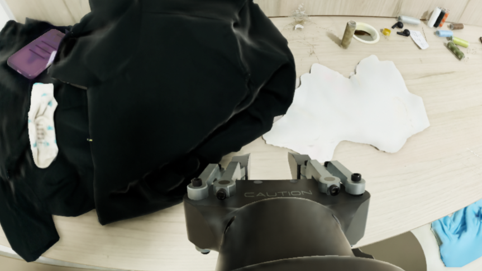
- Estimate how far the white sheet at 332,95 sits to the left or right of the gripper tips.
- right by 11.0 centimeters
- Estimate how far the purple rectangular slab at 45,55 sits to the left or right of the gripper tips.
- left by 40.8 centimeters
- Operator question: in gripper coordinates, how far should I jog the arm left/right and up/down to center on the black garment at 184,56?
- left by 10.2 centimeters / up by 10.1 centimeters
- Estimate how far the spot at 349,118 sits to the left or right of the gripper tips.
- right by 13.0 centimeters
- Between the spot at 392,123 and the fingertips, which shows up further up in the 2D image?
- the spot at 392,123
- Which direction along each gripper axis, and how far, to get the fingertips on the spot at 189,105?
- left by 9.6 centimeters / up by 4.1 centimeters / forward by 7.9 centimeters
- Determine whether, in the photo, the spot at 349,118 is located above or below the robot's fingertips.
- above
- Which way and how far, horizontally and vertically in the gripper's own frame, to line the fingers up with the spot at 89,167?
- left by 24.8 centimeters / down by 4.4 centimeters
